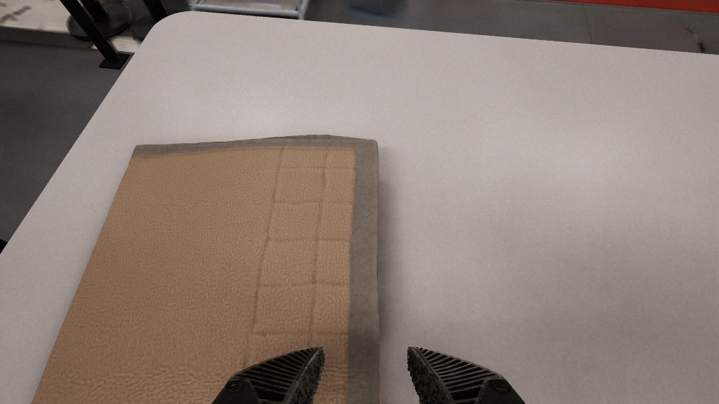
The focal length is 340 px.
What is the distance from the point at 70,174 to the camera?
0.280 meters

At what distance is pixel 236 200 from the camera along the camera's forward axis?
24.0 centimetres

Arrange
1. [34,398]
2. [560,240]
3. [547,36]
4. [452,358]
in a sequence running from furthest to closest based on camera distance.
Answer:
[547,36]
[560,240]
[34,398]
[452,358]

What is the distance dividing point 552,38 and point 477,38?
1.597 metres

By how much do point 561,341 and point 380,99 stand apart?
0.789 feet

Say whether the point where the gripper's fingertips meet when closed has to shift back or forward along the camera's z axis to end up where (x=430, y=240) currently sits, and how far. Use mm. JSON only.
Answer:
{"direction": "forward", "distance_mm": 75}

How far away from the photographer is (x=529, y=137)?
11.72 inches

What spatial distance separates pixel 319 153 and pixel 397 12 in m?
1.743

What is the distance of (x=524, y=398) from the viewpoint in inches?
8.02

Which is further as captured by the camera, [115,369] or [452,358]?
[115,369]

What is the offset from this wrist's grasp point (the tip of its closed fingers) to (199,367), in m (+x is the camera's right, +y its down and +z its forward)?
(-0.093, 0.012, 0.011)

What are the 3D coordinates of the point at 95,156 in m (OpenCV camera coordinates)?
(-0.226, -0.039, 0.289)

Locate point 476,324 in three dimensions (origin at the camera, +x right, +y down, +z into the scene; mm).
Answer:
(78, 81, 224)

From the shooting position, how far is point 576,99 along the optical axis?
0.319 metres

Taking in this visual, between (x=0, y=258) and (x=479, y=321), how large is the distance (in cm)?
34.5

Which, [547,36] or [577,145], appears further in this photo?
[547,36]

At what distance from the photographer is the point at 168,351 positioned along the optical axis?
0.640 feet

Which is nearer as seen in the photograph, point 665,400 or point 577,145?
point 665,400

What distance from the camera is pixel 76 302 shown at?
0.713 ft

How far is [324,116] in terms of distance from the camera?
0.310m

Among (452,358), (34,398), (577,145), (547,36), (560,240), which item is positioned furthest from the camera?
(547,36)

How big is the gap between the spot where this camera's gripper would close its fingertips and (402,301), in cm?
6.1

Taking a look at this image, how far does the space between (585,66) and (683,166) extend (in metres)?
0.129

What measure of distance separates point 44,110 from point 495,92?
5.997ft

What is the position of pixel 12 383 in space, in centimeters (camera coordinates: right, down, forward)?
(-21.4, 11.2, 20.8)

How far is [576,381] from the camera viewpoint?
0.208 metres

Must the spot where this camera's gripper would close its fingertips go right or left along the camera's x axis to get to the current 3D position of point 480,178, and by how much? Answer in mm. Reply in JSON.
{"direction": "right", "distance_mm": 97}
